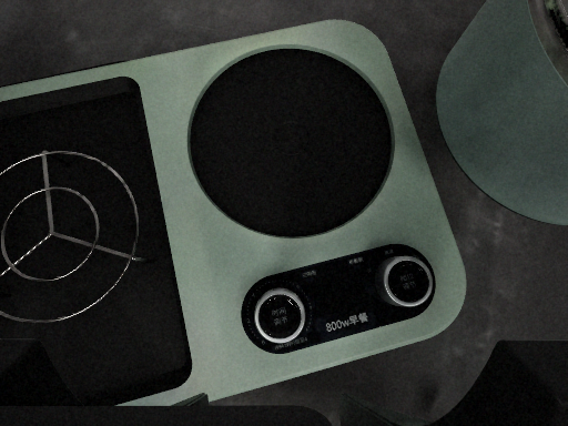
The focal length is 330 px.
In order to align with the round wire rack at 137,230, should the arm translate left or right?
left
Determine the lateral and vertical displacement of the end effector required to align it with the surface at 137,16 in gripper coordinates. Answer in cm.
13.9 cm to the left, 19.5 cm up
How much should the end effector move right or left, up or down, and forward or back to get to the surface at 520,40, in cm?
10.6 cm to the right, 14.6 cm up, 5.2 cm forward
